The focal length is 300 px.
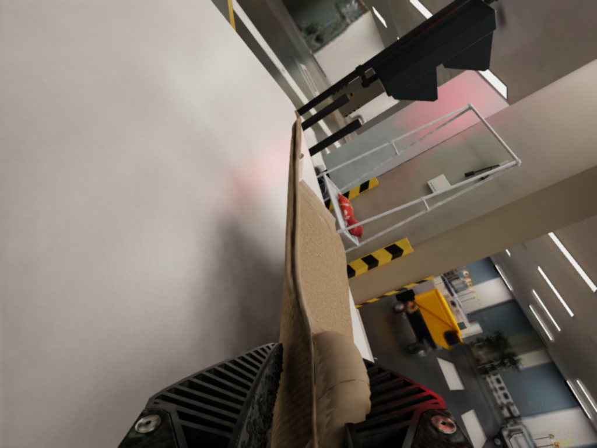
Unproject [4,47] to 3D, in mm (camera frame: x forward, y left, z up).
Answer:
(200, 195, 117)

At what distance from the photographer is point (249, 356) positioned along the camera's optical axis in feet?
0.34

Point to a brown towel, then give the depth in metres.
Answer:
(322, 304), 0.247 metres

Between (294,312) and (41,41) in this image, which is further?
(41,41)

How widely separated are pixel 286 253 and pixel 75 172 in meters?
0.17

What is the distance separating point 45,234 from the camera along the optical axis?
0.554 feet

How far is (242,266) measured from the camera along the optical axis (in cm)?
31.2

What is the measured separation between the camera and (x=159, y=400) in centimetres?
7.6

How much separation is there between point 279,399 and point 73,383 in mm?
112

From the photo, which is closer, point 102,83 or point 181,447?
point 181,447

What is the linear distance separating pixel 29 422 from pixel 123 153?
0.611ft

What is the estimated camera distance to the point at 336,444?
0.221 feet

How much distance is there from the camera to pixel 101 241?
0.640 ft

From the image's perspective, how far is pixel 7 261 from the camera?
149 millimetres

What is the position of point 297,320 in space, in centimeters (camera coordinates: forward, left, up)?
(11.3, 0.1, -3.6)

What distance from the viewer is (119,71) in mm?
288

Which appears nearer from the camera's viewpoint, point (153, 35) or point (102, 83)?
point (102, 83)

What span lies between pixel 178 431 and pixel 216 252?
228mm

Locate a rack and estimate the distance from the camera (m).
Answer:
[348, 235], 2.084 m
